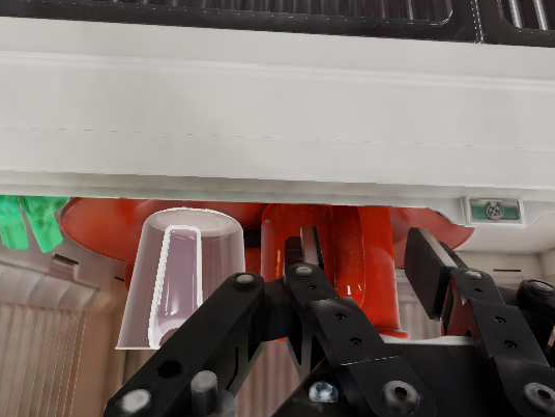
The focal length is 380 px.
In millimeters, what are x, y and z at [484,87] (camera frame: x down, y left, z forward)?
(-46, -78, 143)

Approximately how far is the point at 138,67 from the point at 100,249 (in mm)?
175

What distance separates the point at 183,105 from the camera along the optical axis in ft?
0.449

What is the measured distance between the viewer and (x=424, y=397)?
0.210 feet

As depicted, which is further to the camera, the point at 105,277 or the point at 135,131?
the point at 105,277

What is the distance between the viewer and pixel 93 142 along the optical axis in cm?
13.1

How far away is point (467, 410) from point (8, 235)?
0.183 metres

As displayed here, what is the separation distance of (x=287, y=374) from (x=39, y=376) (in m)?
0.219

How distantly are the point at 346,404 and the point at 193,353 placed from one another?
0.035 metres

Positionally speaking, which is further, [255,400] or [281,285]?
[255,400]

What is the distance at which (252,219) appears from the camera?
0.271m

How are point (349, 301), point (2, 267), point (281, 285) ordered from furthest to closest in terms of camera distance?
point (2, 267)
point (281, 285)
point (349, 301)

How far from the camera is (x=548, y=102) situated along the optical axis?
0.467ft

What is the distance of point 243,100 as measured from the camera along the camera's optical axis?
5.44 inches

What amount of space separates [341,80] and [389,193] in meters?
0.045

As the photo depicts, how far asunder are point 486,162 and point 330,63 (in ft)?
0.219

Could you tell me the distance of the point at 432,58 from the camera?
5.79 inches

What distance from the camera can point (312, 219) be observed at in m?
0.203

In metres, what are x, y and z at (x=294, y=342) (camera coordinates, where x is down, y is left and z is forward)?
(0.041, -0.005, 0.115)

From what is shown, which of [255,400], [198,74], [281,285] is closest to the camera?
[281,285]

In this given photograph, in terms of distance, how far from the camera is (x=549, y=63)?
148 mm

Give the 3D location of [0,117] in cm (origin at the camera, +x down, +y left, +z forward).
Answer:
(-3.0, 9.3, 13.3)

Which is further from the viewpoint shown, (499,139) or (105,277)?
(105,277)
